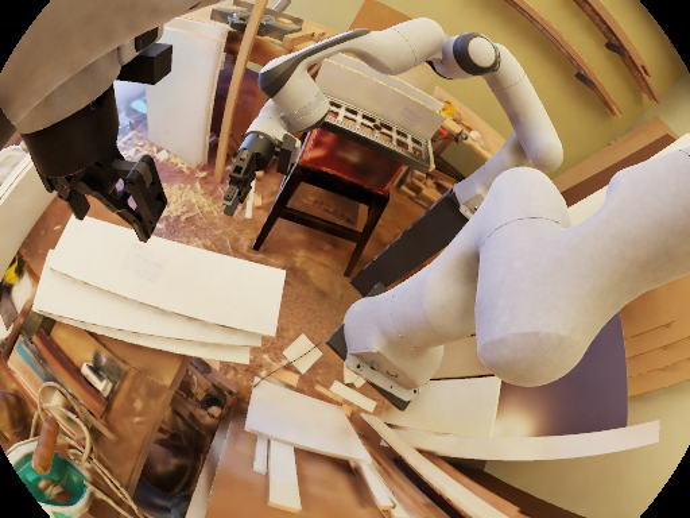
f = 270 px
- farther one between the cream rectangular panel near column 332, row 424 and pixel column 103, row 292: the cream rectangular panel near column 332, row 424
- pixel column 97, row 378 range from camera: 11.3 inches
- pixel column 407, row 247 distance to camera: 42.0 inches
- pixel column 380, row 208 z distance from camera: 42.4 inches
- pixel column 419, row 234 vs pixel column 523, row 227 nearer camera: pixel column 523, row 227
- range to pixel column 396, row 300: 14.3 inches
